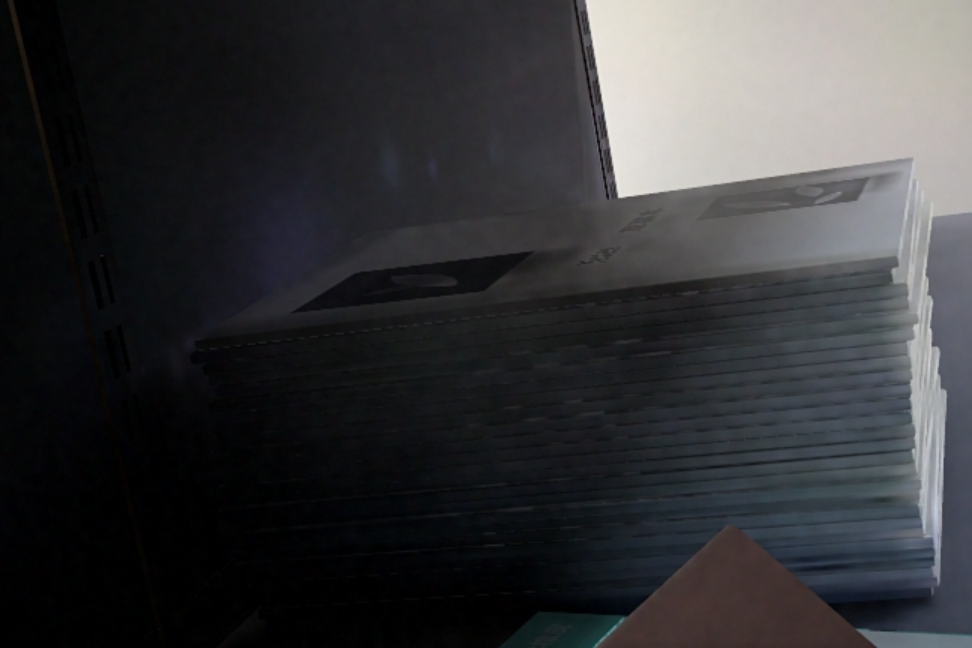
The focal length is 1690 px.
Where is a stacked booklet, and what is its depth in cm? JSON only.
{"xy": [707, 351], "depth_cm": 53.6}
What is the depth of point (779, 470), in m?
0.541
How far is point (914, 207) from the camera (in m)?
0.633
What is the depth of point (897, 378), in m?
0.523
